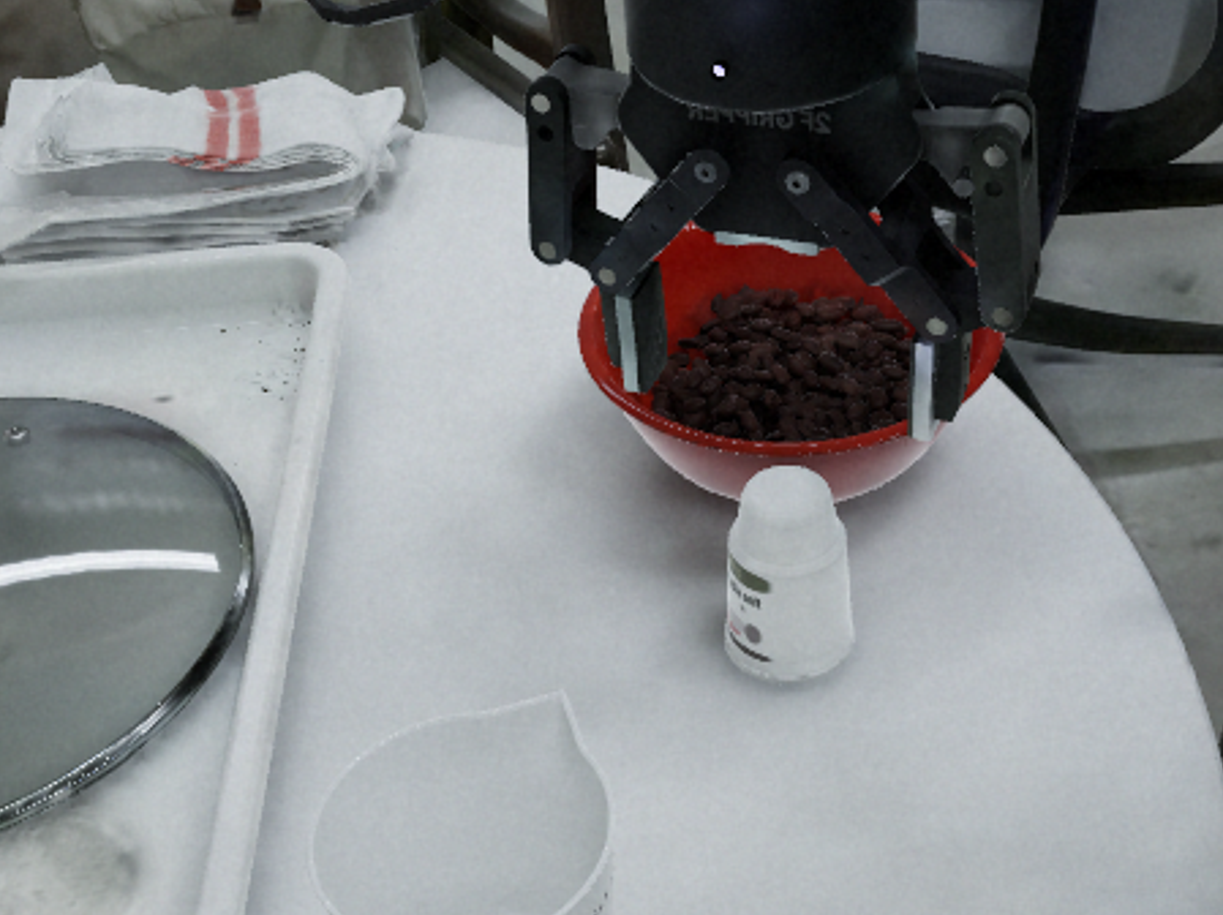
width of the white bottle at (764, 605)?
Maybe 4.2 centimeters.
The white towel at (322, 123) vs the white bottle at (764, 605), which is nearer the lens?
The white bottle is nearer.
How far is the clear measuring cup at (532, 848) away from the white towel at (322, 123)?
They're about 44.9 centimeters apart.
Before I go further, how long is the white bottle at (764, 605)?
I make the white bottle at (764, 605) about 7.7 centimeters.
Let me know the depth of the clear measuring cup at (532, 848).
Looks like 52.2 centimeters.
